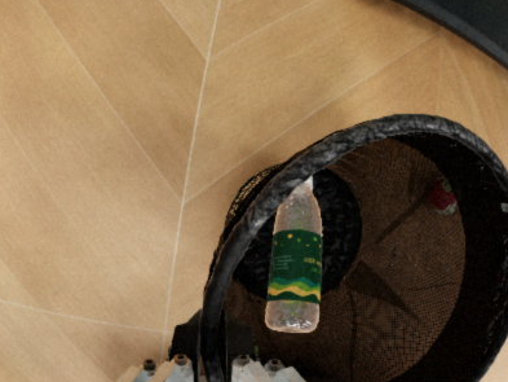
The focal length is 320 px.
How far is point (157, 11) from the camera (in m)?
0.369
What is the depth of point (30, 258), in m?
0.420
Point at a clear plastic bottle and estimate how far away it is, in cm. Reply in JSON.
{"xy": [296, 293], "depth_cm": 29.0}
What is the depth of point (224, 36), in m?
0.388
